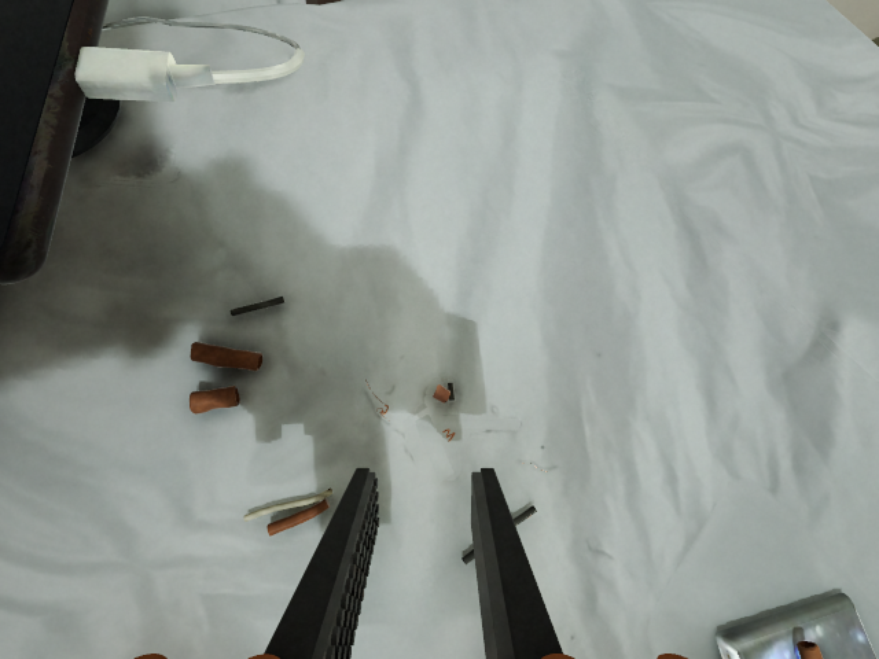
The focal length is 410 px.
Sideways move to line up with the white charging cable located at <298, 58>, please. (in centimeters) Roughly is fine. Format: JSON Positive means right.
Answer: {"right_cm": -4}
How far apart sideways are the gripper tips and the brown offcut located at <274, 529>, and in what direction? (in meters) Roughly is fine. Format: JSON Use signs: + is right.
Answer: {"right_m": -0.06}
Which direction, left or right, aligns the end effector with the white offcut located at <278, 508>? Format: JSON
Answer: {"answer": "left"}
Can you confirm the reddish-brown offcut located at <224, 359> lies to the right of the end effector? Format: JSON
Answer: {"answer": false}
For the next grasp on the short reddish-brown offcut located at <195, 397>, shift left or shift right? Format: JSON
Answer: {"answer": "left"}
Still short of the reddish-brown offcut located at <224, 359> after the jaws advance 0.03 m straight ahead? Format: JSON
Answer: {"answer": true}
